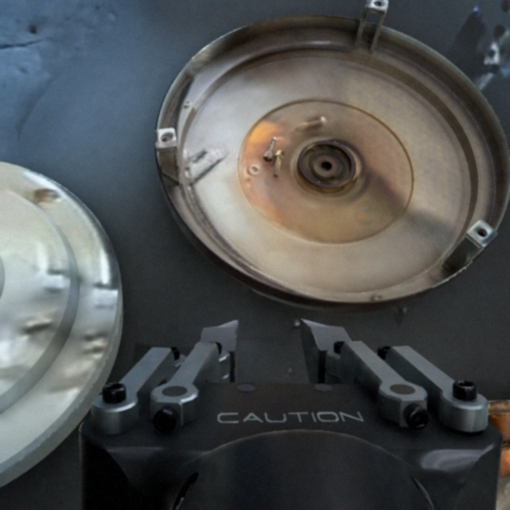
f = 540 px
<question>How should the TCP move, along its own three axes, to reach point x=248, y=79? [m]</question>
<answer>left: 0.009 m / up: 0.127 m / forward: 0.150 m</answer>
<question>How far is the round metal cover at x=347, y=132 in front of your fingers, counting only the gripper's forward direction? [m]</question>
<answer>0.135 m</answer>
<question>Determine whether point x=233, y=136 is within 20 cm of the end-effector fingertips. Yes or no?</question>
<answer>yes</answer>
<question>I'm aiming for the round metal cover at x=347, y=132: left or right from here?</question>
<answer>right</answer>
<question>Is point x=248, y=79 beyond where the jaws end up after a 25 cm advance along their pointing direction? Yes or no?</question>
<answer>no</answer>
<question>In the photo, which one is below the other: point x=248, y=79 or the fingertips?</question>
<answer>the fingertips</answer>
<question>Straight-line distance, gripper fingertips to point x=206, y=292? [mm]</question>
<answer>100 mm</answer>
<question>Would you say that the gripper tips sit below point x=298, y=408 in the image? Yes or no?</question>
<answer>no</answer>
